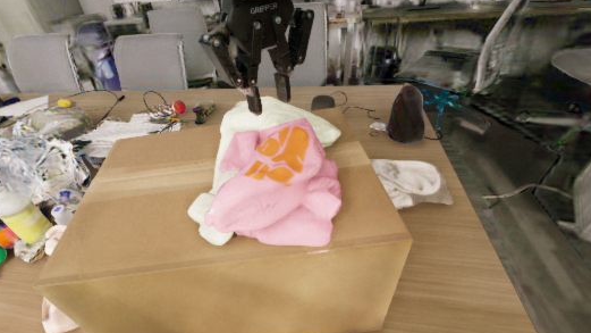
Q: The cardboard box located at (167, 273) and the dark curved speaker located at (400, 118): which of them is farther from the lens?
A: the dark curved speaker
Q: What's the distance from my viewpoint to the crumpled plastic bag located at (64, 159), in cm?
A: about 80.2 cm
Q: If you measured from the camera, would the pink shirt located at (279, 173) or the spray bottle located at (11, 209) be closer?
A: the pink shirt
